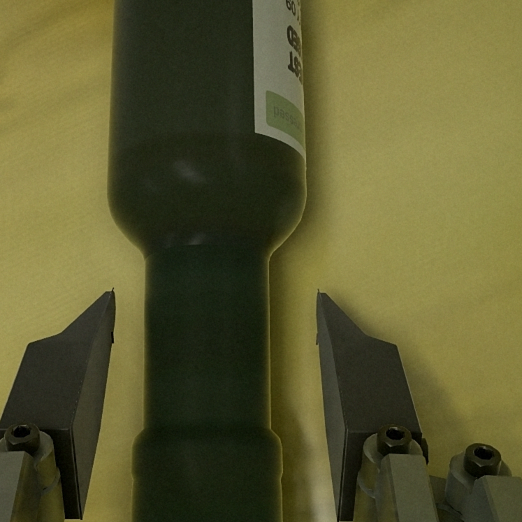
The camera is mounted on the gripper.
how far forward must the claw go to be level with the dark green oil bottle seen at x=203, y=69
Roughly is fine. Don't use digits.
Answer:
One centimetre
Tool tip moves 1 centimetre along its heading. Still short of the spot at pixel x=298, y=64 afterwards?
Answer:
Yes
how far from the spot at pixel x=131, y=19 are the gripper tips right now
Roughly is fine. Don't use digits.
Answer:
Seven centimetres
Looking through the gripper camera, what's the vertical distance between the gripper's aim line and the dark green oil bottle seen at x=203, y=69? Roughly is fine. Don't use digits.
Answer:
Up: five centimetres
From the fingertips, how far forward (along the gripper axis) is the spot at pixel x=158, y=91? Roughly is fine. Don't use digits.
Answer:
One centimetre
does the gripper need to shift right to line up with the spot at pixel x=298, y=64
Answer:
Yes
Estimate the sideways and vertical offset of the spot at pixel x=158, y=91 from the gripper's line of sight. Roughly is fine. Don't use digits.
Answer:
Left: one centimetre / up: five centimetres
